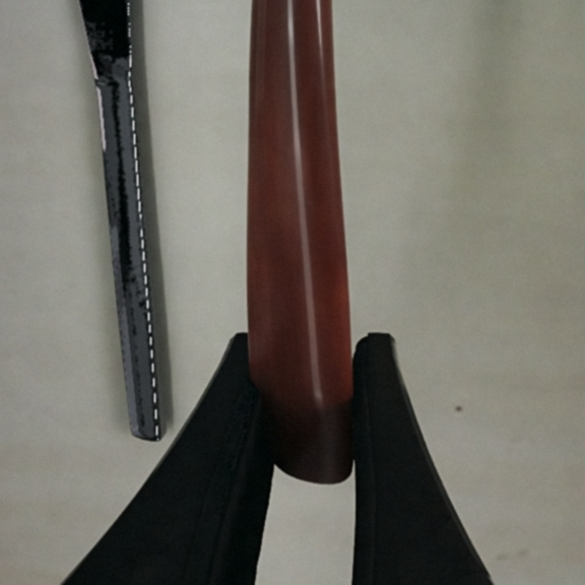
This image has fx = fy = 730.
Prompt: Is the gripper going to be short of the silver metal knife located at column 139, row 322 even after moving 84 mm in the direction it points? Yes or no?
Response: No.

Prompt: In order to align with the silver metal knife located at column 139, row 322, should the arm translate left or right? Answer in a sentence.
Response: With the gripper as reference, the silver metal knife located at column 139, row 322 sits to the left.

